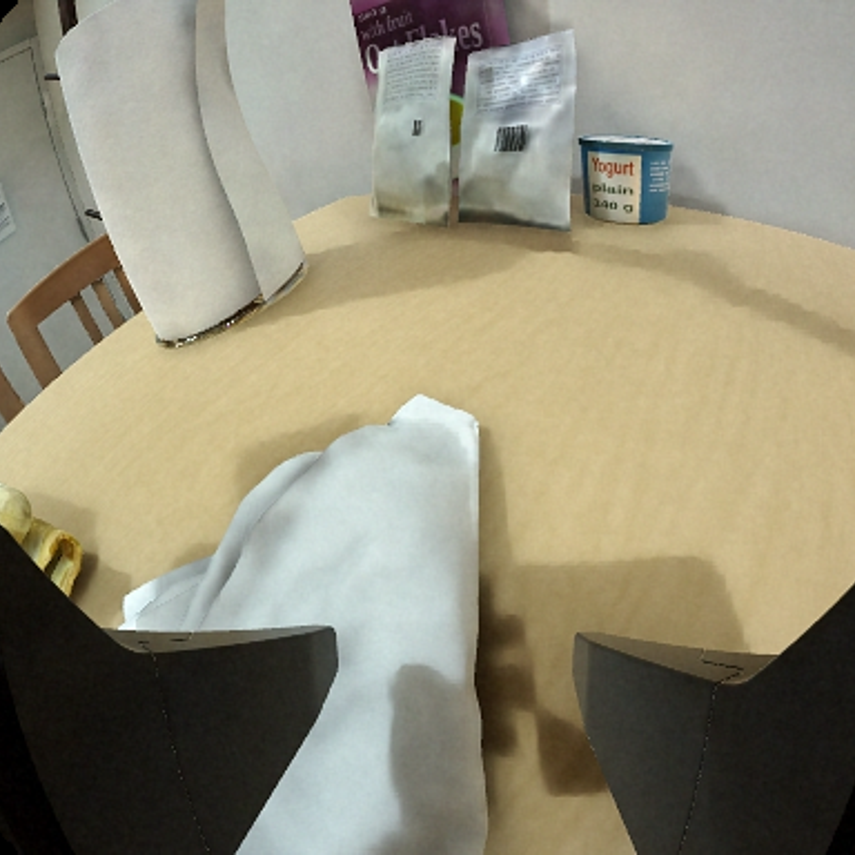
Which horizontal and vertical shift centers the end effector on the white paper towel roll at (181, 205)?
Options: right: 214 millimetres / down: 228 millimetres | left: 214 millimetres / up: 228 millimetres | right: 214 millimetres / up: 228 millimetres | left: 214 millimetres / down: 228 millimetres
left: 214 millimetres / up: 228 millimetres
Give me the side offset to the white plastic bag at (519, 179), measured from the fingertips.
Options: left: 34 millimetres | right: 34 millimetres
right: 34 millimetres
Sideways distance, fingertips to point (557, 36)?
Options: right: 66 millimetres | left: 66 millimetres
right: 66 millimetres
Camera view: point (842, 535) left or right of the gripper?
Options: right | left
right
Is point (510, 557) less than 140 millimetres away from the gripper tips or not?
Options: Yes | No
Yes
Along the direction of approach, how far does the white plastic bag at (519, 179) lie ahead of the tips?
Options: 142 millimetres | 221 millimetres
221 millimetres
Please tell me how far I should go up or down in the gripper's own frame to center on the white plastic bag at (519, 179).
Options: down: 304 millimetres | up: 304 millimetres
up: 304 millimetres
